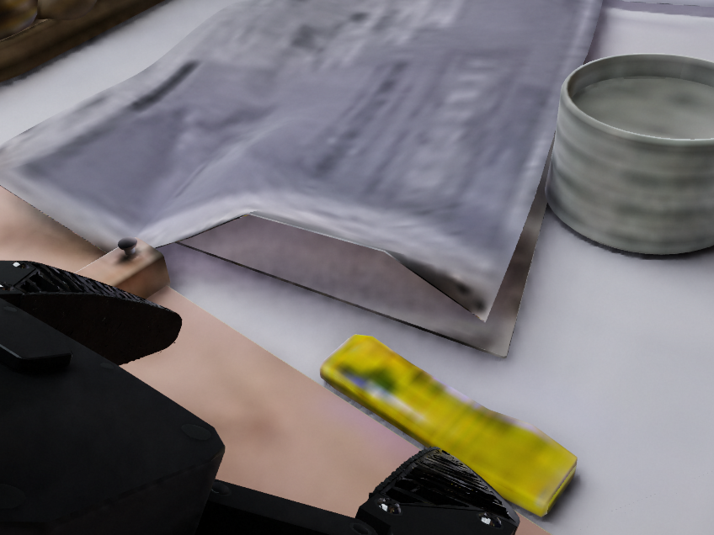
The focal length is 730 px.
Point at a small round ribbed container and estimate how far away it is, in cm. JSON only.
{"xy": [677, 178], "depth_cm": 28.6}
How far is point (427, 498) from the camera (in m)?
0.152
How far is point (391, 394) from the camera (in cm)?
25.4
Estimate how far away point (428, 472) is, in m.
0.162
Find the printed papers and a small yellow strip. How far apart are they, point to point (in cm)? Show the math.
Printed papers: at (258, 128), depth ~ 41.1 cm
Small yellow strip: at (463, 423), depth ~ 24.3 cm
Difference across the image ~ 14.9 cm
Depth difference = 41.1 - 24.3 = 16.8 cm
Straight-line distance = sqrt(difference across the image**2 + depth difference**2) = sqrt(14.9**2 + 16.8**2) = 22.5 cm
